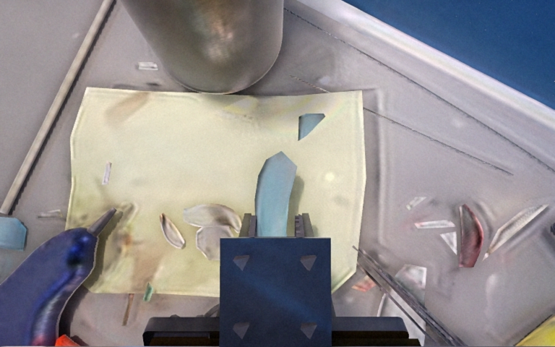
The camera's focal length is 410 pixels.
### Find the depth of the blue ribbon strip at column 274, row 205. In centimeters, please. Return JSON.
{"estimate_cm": 22.2}

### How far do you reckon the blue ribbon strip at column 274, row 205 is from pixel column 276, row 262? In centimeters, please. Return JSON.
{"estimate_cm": 12.2}

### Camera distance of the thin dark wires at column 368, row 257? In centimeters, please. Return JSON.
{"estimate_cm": 24.5}

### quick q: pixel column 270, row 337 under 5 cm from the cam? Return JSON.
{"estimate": false}

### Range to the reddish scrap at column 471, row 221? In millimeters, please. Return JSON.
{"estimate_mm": 254}

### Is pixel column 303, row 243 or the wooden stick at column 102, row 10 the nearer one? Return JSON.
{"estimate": "pixel column 303, row 243"}

